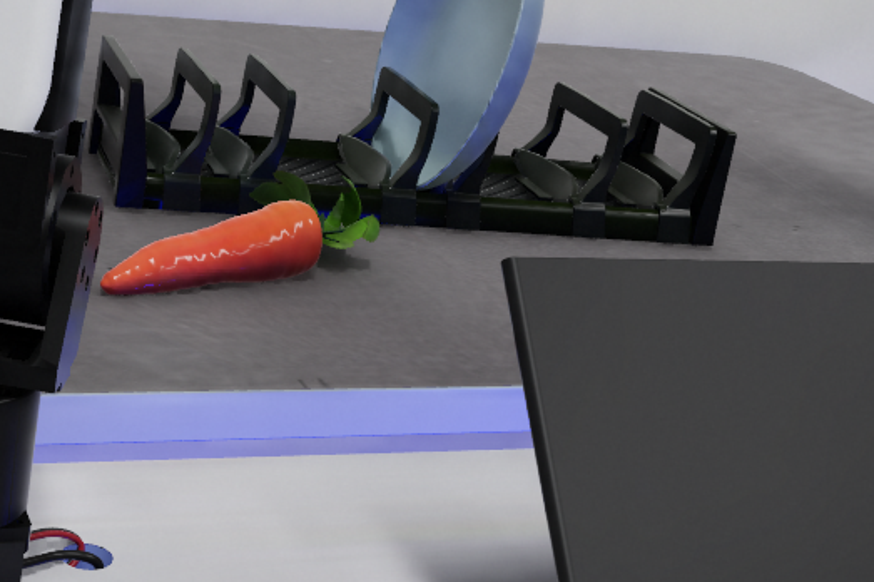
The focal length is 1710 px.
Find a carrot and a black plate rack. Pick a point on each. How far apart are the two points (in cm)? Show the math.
Carrot: pixel (279, 234), depth ≈ 91.8 cm
Black plate rack: pixel (147, 176), depth ≈ 101.1 cm
Difference in the image plane ≈ 8.4 cm
Depth difference = 101.1 - 91.8 = 9.3 cm
Straight-line distance = √(difference in the image plane² + depth difference²) = √(8.4² + 9.3²) = 12.5 cm
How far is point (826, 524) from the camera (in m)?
0.57
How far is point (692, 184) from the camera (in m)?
1.10
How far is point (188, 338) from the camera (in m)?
0.84
